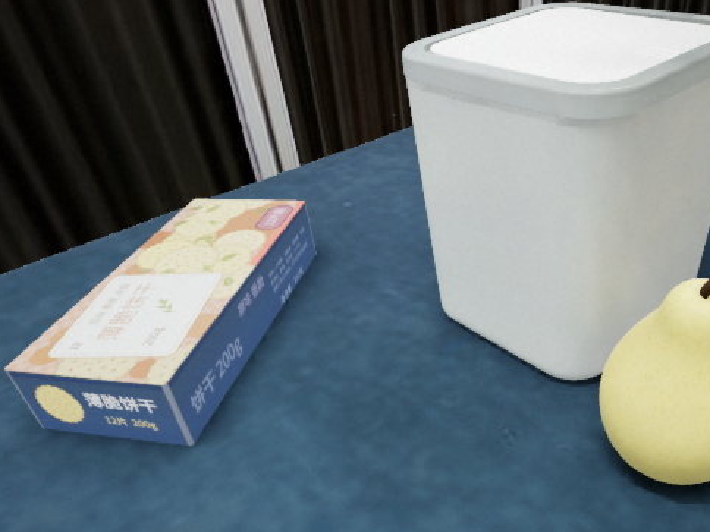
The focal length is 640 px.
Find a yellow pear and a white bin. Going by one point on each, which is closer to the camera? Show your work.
Yellow pear: at (679, 361), depth ≈ 25.9 cm
White bin: at (584, 249), depth ≈ 30.7 cm
Depths: 25.9 < 30.7
Answer: yellow pear
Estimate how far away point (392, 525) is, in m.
0.302
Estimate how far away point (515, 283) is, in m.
0.350
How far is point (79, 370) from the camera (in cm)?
33.9
